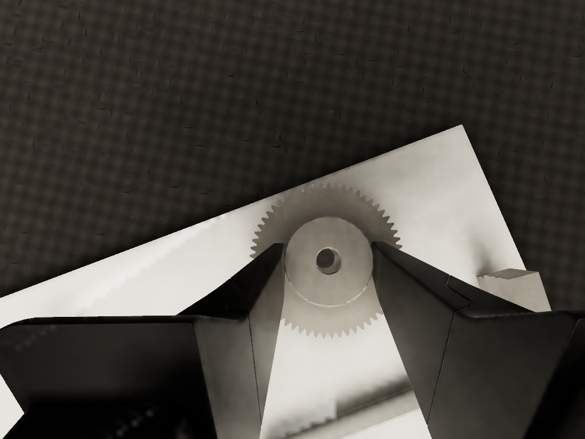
What's the range from the camera to the large grey gear at (329, 299), in inches?
about 4.1 inches

depth of the point at (274, 201)
(in inches)
about 5.7 inches

At what distance from the camera does the point at (204, 235) appear, in inches?
about 5.7 inches

So how far away from us is the point at (51, 311) in this picture, in inches?
about 5.7 inches

What's the as-the-crow-flies distance from the point at (274, 201) to the large grey gear at (329, 299), in inches?
about 2.4 inches

I need the actual distance from the point at (385, 178) to the point at (51, 311), not the on-screen one. (in inches)
about 7.1 inches

